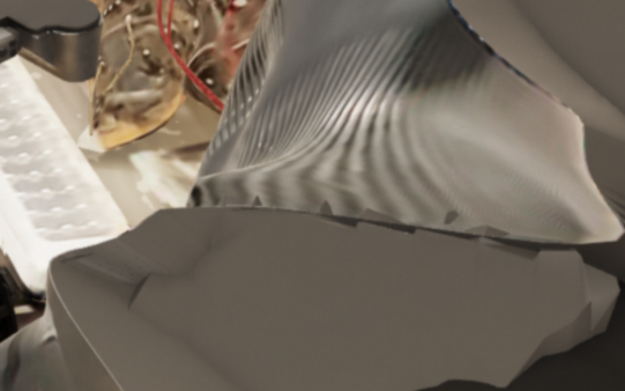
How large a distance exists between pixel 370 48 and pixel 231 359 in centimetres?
21.5

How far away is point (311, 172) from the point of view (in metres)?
1.695

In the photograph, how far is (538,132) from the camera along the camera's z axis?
5.415 ft

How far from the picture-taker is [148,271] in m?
1.617

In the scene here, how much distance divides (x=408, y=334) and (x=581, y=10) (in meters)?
0.215

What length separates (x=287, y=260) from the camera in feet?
5.359

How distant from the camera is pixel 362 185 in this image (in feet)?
5.524

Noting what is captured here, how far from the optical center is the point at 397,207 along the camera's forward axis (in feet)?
5.488

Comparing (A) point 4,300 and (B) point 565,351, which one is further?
(A) point 4,300

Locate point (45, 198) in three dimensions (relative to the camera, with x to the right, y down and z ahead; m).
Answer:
(-0.177, 0.002, 2.234)

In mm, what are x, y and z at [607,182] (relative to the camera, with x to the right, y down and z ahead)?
(142, -6, 1637)

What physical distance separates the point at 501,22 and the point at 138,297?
247 mm

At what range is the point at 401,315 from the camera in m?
1.621

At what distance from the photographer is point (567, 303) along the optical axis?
5.358 feet

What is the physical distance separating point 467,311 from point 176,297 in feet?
0.461

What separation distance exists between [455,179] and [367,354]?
116 mm

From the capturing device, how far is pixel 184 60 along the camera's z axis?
91.25 inches

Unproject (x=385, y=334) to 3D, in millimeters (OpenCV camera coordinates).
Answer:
(35, 66, 1612)

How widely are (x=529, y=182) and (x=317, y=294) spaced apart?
12.2 cm

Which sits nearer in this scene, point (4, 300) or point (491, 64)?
point (491, 64)
